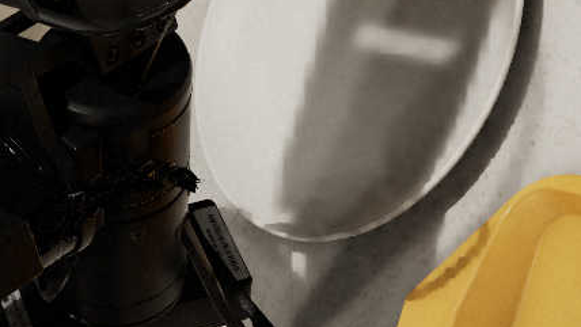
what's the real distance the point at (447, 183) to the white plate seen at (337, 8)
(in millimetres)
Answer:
118mm
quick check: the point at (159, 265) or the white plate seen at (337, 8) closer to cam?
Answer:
the point at (159, 265)
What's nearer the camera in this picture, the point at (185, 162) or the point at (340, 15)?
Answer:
the point at (185, 162)
